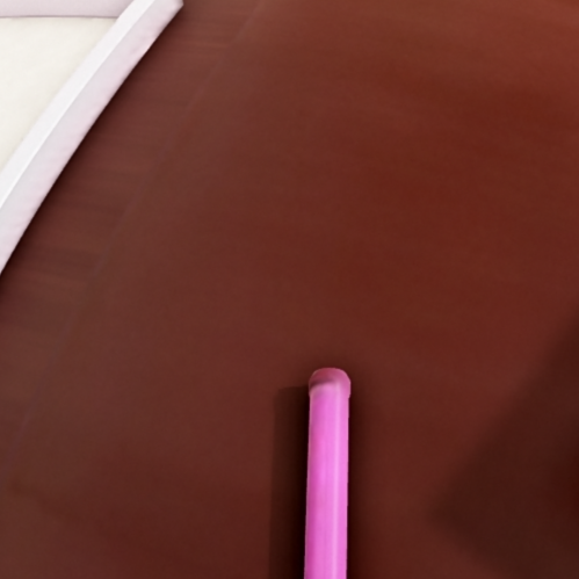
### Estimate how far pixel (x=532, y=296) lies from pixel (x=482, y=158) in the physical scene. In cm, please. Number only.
4.1

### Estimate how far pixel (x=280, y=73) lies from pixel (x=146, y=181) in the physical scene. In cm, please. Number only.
5.0

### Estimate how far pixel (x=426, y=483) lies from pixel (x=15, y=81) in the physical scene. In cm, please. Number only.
16.4

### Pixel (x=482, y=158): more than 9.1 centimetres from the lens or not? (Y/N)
Y

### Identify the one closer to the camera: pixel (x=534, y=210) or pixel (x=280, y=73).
pixel (x=534, y=210)

